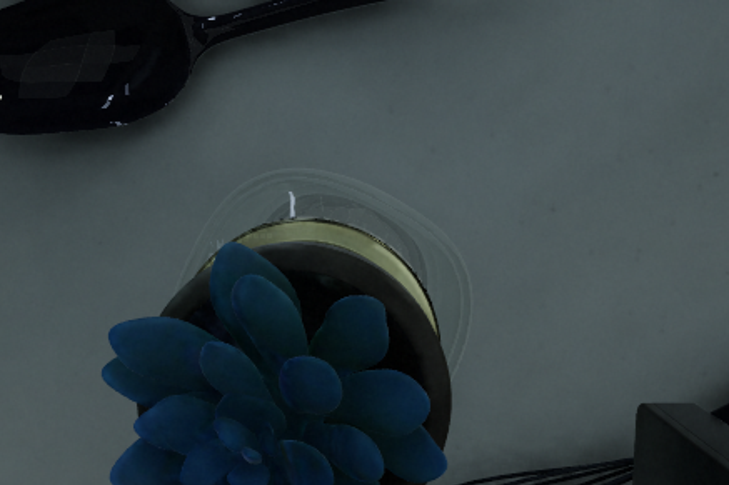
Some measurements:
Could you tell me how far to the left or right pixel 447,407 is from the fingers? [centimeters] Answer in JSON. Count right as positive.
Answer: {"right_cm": 2.6}
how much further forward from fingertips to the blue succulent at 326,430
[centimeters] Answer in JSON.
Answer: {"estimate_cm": 3.9}
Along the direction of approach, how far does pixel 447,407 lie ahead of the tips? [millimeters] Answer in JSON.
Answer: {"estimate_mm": 53}
